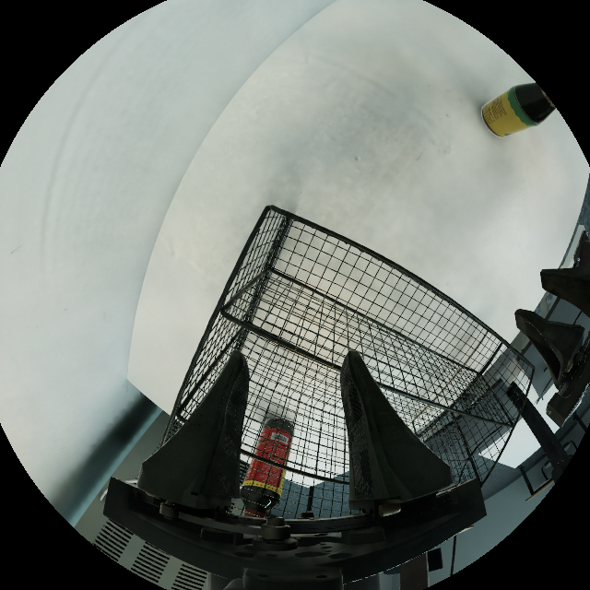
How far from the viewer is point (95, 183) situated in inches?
5.23

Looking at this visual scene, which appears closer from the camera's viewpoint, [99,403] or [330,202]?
[330,202]

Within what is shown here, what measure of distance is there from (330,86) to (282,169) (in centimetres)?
13.8

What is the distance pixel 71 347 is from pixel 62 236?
18.0cm

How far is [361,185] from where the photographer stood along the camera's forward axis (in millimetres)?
233

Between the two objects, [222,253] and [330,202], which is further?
[222,253]

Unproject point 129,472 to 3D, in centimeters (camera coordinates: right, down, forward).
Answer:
(-43.9, 47.1, 33.2)

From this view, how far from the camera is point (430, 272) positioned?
0.825ft

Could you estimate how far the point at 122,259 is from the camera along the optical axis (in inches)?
9.51

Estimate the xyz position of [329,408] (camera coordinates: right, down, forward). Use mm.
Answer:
(60, 198, 348)

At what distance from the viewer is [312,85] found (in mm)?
194

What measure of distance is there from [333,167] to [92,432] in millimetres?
778

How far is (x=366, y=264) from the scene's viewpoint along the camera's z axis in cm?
26.3

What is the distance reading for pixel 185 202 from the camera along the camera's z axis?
0.270 m

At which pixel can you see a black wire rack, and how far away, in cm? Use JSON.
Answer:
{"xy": [283, 343], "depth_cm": 13.5}

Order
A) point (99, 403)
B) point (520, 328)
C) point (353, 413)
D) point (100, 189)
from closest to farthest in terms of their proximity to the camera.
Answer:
point (353, 413)
point (520, 328)
point (100, 189)
point (99, 403)

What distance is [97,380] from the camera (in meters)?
0.296

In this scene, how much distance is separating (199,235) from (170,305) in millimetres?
134
